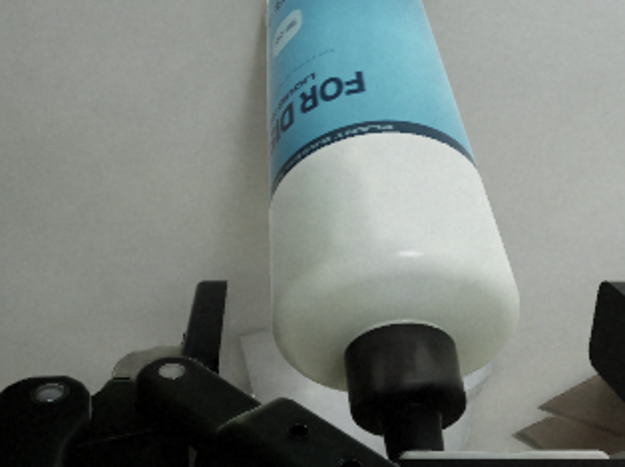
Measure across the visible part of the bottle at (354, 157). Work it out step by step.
True span ~ 5.7 cm
Edge pixels: (268, 159), (473, 155)
Span in pixels = sqrt((473 - 268)**2 + (159 - 155)**2) = 205 px
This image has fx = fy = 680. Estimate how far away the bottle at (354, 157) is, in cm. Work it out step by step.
Distance from the camera = focal length * true span / span in pixels = 680 * 5.7 / 205 = 18.9 cm
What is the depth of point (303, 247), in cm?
16.1
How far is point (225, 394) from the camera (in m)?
0.105
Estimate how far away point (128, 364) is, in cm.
12.3
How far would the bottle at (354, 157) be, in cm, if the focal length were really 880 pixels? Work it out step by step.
Distance from the camera = focal length * true span / span in pixels = 880 * 5.7 / 205 = 24.5 cm
